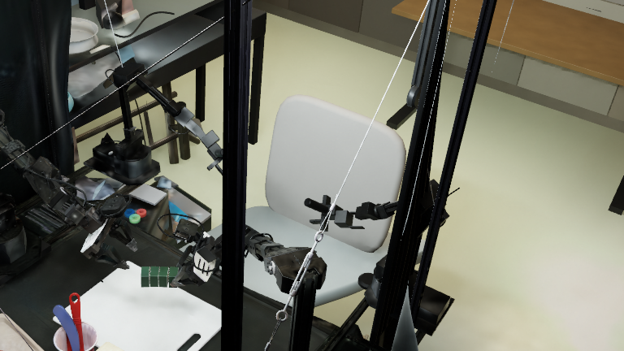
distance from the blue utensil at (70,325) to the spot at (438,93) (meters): 0.99
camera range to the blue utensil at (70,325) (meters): 1.74
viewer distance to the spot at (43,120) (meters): 2.22
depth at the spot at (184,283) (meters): 1.80
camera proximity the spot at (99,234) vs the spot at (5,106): spot at (99,234)
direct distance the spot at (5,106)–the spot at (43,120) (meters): 0.18
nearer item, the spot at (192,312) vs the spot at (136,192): spot at (192,312)
